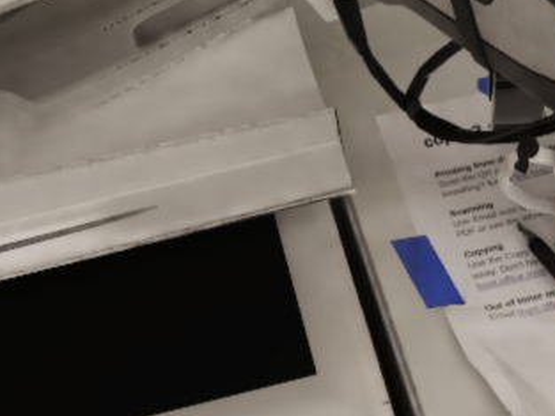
What's the distance from my viewpoint to the spot at (392, 300)? No need to be exact. -> 0.89 metres
How far back from the lens is the spot at (155, 227)? No need to be exact. -> 0.68 metres
Estimate, in the real 3D scene, the distance from the spot at (334, 321) to the spot at (155, 227). No need to be exact. -> 0.23 metres
Distance of the spot at (45, 158) relative to the spot at (266, 195)? No need to be exact. -> 0.16 metres
Distance, the spot at (293, 80) to the spot at (387, 204)? No need to be exact. -> 0.20 metres
